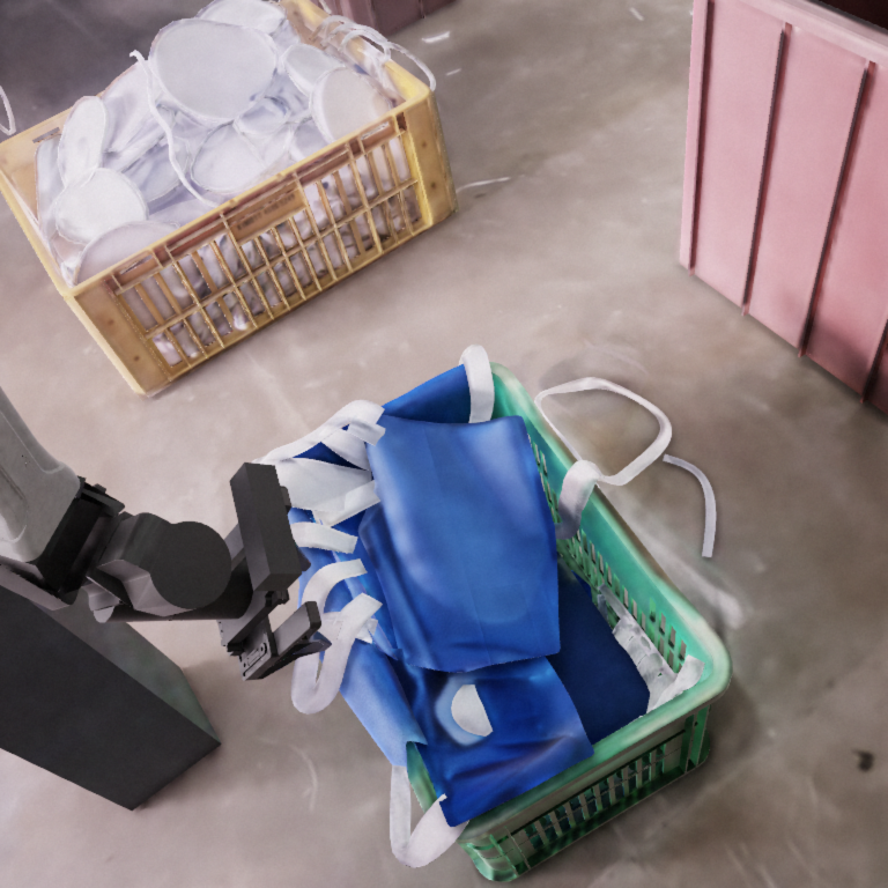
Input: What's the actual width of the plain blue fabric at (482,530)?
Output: 23.2 centimeters.
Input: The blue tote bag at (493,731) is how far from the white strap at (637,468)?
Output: 45.8 centimeters.
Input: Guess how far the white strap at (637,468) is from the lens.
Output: 121.7 centimeters.
